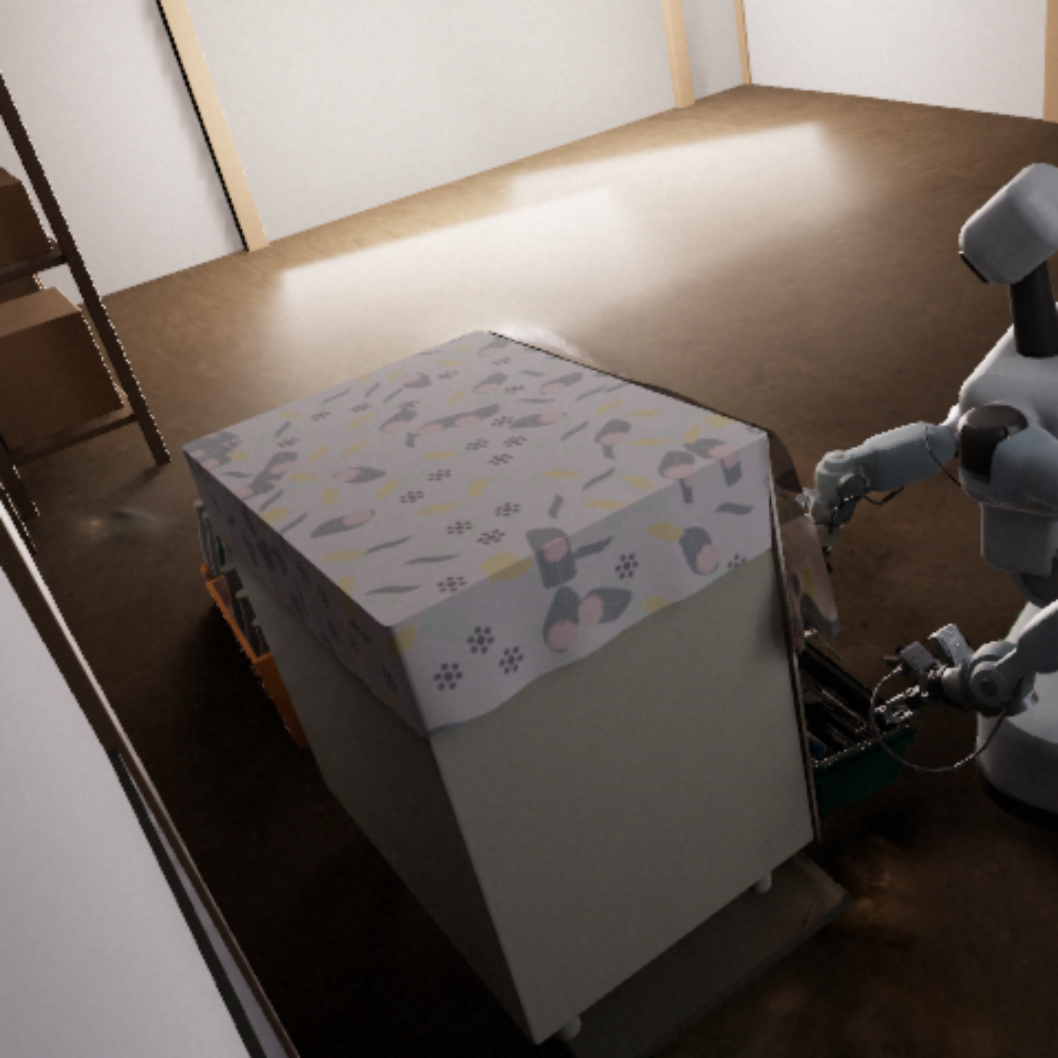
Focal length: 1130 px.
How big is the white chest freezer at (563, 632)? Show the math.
Actual size ≈ 105.2 cm
Endpoints: (435, 346), (695, 927)
Apparent size = √((695 - 435)² + (927 - 346)²) = 637 px
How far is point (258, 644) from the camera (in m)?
2.406
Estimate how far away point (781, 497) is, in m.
1.547
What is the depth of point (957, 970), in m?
1.799
